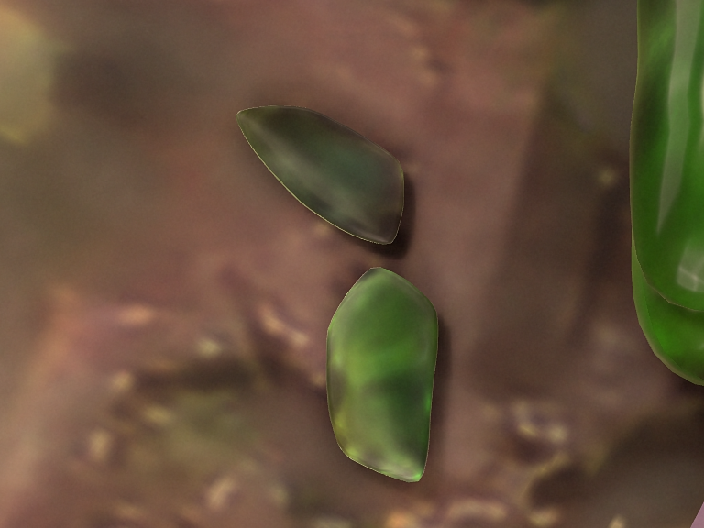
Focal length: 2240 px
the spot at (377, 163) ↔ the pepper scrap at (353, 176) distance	0.7 centimetres
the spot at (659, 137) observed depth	46.3 centimetres
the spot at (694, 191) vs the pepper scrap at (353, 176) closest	the spot at (694, 191)
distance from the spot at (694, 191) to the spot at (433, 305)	8.9 centimetres
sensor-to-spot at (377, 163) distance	53.7 centimetres
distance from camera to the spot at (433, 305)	52.5 centimetres
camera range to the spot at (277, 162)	53.9 centimetres
